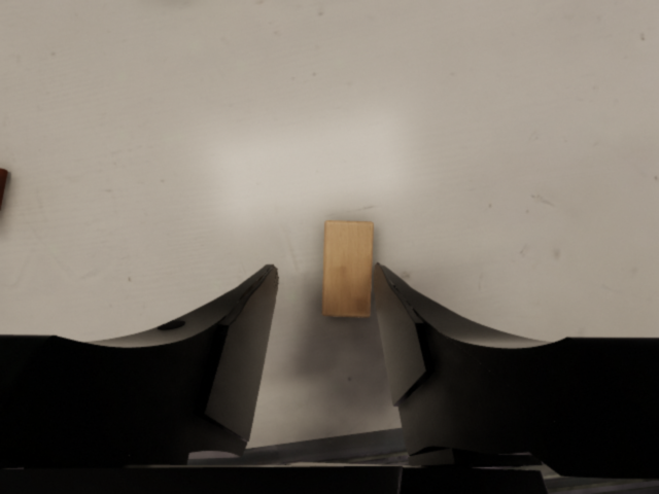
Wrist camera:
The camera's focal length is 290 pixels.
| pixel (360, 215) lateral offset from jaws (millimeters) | right: 23 |
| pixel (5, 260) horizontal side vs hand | left |
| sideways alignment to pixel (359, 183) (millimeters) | right: 22 |
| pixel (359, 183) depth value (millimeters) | 193 |
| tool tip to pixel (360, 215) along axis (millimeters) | 55 |
